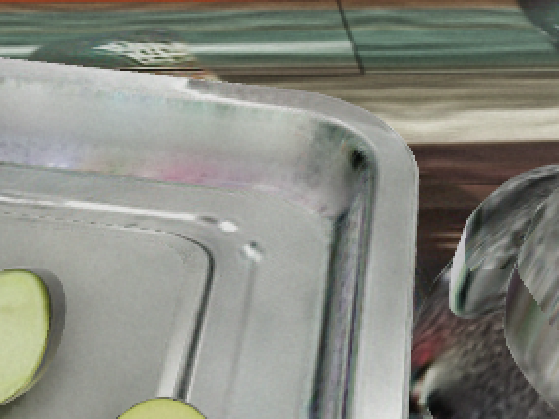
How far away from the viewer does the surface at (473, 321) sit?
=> Roughly 292mm from the viewpoint.
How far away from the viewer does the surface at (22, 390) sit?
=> Around 277mm.
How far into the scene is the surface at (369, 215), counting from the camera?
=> Somewhere near 319mm.
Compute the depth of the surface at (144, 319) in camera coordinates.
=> I'd estimate 306mm.
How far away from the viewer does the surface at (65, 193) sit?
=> Approximately 347mm.
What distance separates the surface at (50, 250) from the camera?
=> The depth is 324mm.
